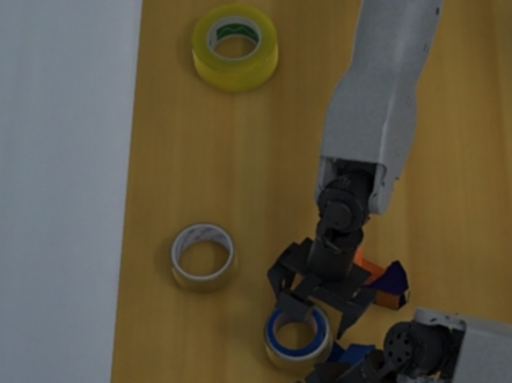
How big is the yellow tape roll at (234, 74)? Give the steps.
True size ≈ 13.9 cm
Opposite edges: (234, 3), (234, 91)
Size in the image = 91 − 3 = 88 px
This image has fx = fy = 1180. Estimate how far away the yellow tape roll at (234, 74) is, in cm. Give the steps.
Distance from the camera = focal length × true size ÷ size in the image = 1180 × 13.9 ÷ 88 = 186.4 cm
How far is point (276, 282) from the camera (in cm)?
155.6
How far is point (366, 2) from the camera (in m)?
1.528
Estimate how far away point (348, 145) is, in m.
1.467
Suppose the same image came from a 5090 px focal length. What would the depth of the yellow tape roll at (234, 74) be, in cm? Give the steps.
Distance from the camera = focal length × true size ÷ size in the image = 5090 × 13.9 ÷ 88 = 804.0 cm
